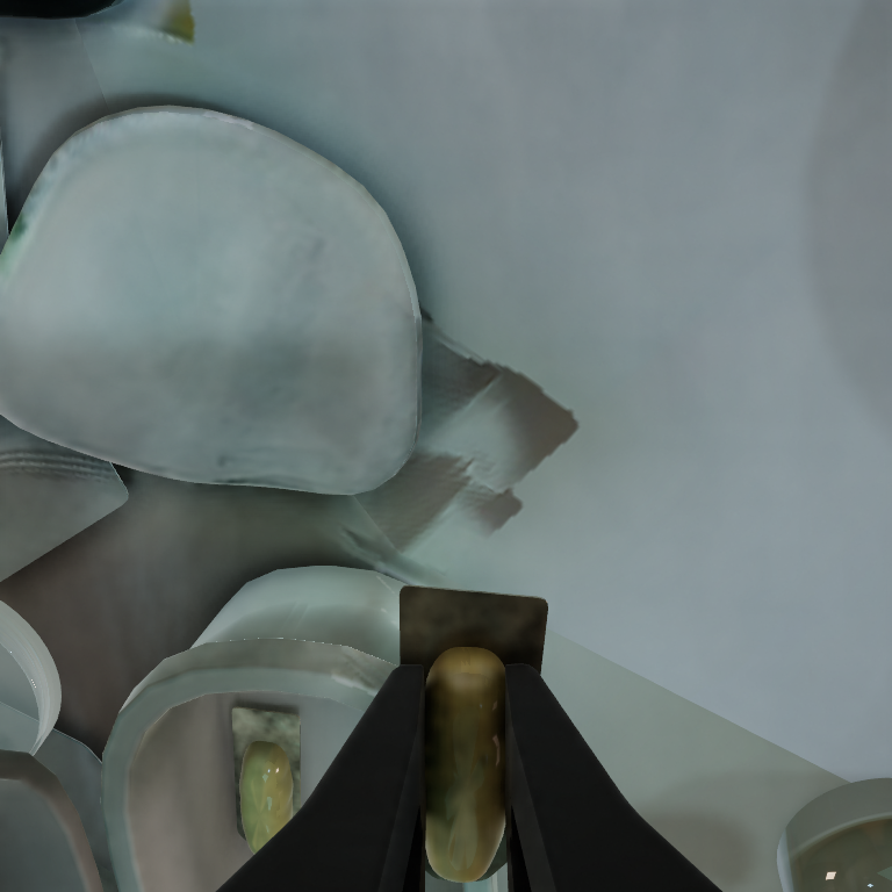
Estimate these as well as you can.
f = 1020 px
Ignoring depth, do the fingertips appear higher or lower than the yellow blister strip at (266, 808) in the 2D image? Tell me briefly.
In the 2D image, the fingertips appear higher than the yellow blister strip at (266, 808).
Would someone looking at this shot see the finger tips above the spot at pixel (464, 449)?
No.
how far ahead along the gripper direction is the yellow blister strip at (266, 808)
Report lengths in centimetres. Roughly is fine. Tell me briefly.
Looks like 6 cm.
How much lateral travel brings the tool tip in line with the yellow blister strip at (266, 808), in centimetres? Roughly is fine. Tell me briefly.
4 cm to the left or so.
